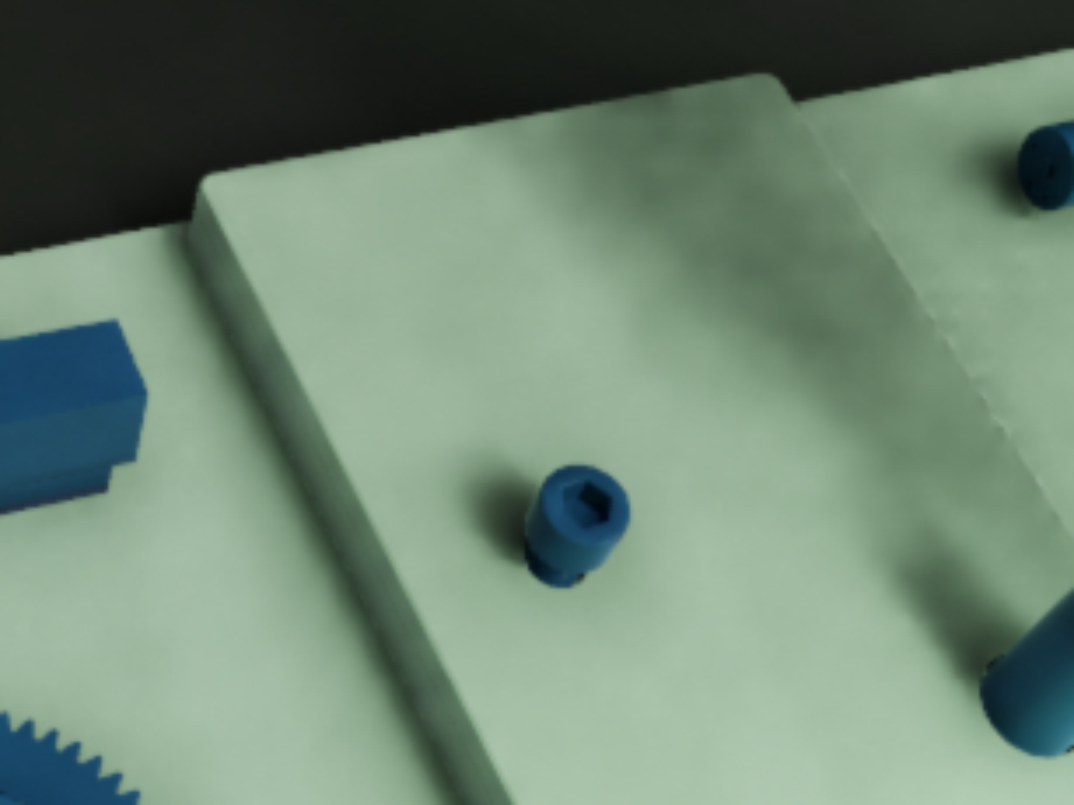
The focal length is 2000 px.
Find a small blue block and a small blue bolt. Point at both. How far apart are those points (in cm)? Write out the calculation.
Small blue block: at (19, 404), depth ~ 25.0 cm
Small blue bolt: at (575, 526), depth ~ 26.3 cm
Gap across the image ~ 7.1 cm
Depth gap = 26.3 - 25.0 = 1.3 cm
Total distance = sqrt(gap across the image**2 + depth gap**2) = sqrt(7.1**2 + 1.3**2) = 7.2 cm
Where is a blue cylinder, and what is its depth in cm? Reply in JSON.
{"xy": [1047, 712], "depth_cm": 27.7}
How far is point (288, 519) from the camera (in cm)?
28.4
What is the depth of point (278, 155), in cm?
32.7
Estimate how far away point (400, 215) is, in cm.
30.0
